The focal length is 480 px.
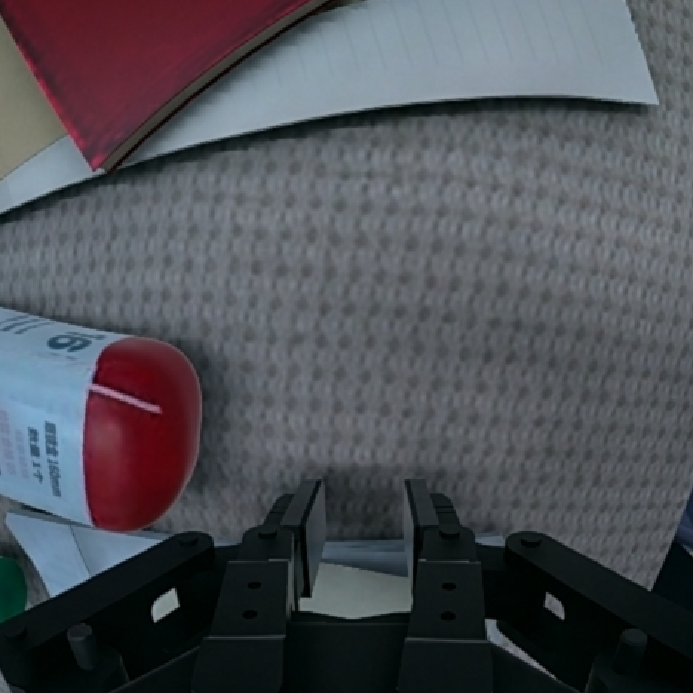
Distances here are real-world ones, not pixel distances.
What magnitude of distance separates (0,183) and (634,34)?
0.715 feet

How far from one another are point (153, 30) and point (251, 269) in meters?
0.082

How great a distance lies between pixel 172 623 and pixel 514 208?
15.0cm

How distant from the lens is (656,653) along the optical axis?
56 millimetres

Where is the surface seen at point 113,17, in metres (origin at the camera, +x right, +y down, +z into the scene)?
(-0.072, -0.101, 0.111)

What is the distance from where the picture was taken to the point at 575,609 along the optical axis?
0.246 feet

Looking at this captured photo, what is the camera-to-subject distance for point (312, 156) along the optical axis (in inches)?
5.49

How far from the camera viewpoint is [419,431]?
0.155m

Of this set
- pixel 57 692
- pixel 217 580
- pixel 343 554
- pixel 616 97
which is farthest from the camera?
pixel 343 554

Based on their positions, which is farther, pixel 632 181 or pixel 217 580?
pixel 632 181

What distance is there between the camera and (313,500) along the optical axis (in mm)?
130

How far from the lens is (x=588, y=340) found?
0.146m

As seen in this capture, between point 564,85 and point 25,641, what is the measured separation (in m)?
0.187

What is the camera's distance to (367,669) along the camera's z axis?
6.1 cm

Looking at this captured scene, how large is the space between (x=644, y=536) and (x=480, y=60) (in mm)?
187

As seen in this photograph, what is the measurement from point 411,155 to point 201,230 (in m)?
0.069

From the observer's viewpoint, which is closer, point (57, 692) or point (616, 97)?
point (57, 692)

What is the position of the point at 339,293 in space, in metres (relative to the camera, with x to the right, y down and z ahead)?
(-0.002, -0.016, 0.148)

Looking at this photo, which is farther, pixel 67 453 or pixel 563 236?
pixel 563 236

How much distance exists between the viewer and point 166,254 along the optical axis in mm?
148

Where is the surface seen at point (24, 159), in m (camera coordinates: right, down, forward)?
(-0.111, -0.066, 0.132)

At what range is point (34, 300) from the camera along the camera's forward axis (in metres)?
0.154

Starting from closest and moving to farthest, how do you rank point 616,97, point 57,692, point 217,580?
point 57,692 < point 217,580 < point 616,97
